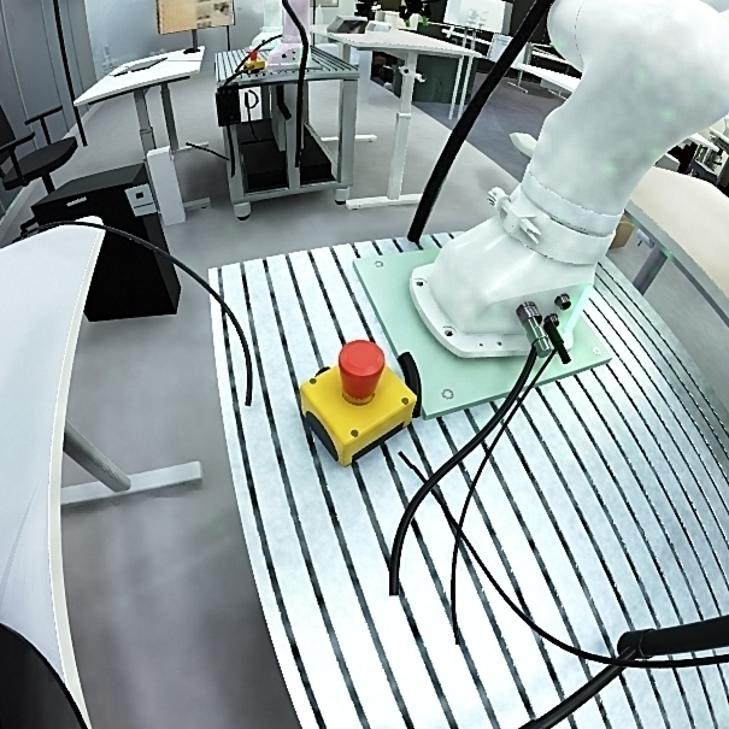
Which sits closer to the camera, the emergency stop button at 354,421 or the spot at 216,618, in this frame?
Answer:
The emergency stop button at 354,421 sits closer.
Would the spot at 474,674 be farther from the viewpoint than the spot at 563,228? Return a boolean.
Answer:
false
The spot at 198,572 further away than the spot at 623,519? Return a boolean.
Answer:
true
Range to the spot at 333,277 (mm)?
Answer:
485 millimetres from the camera.
